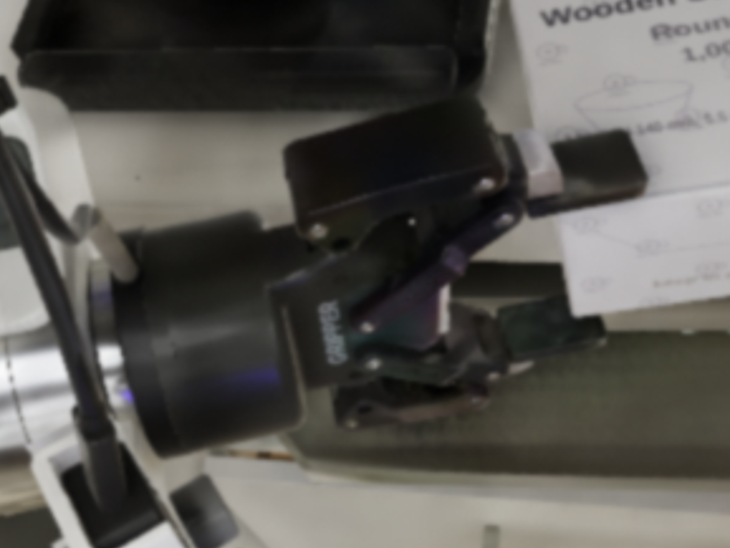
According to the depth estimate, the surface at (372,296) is 32.0 cm from the camera.
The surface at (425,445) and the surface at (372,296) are 37.8 cm apart.
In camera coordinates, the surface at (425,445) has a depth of 68.1 cm.
